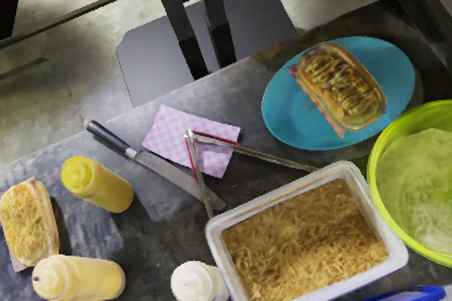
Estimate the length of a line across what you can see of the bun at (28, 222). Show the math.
Physical size: about 10.0 cm
Edge pixels: (4, 229), (54, 216)
Size in the image = sqrt((54 - 4)^2 + (229 - 216)^2) = 52 px
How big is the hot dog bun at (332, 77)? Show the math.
Physical size: about 17.1 cm
Edge pixels: (310, 48), (369, 124)
Size in the image = sqrt((369 - 310)^2 + (124 - 48)^2) = 96 px
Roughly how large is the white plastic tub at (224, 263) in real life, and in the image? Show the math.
Physical size: about 25.7 cm
Edge pixels: (224, 281), (377, 211)
Size in the image = sqrt((377 - 224)^2 + (281 - 211)^2) = 168 px
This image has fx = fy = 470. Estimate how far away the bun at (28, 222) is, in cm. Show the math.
Distance = focal length * physical size / size in the image = 470 * 10.0 / 52 = 90.4 cm
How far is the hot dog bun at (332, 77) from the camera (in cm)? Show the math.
Distance = focal length * physical size / size in the image = 470 * 17.1 / 96 = 83.7 cm
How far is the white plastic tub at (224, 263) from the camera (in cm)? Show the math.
Distance = focal length * physical size / size in the image = 470 * 25.7 / 168 = 71.9 cm
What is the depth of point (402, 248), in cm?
67.2
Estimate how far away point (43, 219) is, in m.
0.872
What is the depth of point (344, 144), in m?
0.812
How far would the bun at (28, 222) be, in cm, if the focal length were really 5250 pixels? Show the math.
Distance = focal length * physical size / size in the image = 5250 * 10.0 / 52 = 1009.6 cm
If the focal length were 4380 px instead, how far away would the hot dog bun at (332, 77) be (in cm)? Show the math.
Distance = focal length * physical size / size in the image = 4380 * 17.1 / 96 = 780.2 cm
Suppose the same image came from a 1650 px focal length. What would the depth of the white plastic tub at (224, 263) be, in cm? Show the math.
Distance = focal length * physical size / size in the image = 1650 * 25.7 / 168 = 252.4 cm
